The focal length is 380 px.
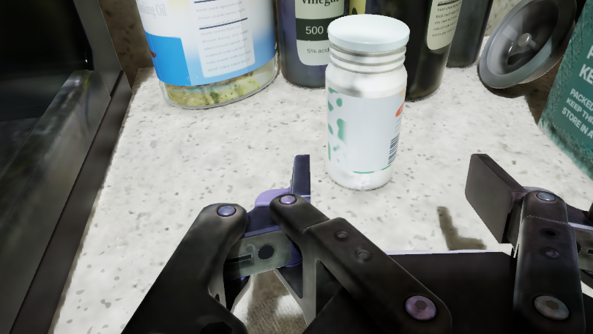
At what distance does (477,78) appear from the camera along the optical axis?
354mm

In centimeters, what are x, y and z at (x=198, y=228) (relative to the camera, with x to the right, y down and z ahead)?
(-2.6, 1.7, 10.7)

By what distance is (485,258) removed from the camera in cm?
9.4

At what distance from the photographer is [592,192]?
0.231 metres

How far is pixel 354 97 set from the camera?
0.198m

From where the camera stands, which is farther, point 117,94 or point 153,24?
point 117,94

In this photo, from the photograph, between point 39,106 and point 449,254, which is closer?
point 449,254

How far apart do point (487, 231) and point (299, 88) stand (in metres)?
0.208

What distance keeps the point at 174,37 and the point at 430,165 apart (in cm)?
20.7

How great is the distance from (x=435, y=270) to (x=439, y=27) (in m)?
0.245

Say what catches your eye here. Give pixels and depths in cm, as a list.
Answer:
- small white bottle (373,52): 18.1 cm
- round strainer (501,66): 34.7 cm

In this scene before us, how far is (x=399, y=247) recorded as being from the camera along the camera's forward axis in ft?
0.681

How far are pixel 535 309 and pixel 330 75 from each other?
0.515 feet

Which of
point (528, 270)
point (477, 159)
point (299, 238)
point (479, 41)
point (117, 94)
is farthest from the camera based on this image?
point (479, 41)

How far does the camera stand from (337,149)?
0.749 ft

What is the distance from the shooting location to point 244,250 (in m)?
0.116

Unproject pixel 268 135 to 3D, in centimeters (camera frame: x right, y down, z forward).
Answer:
(-2.1, -2.5, 29.5)

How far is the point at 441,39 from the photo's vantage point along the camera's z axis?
289 millimetres
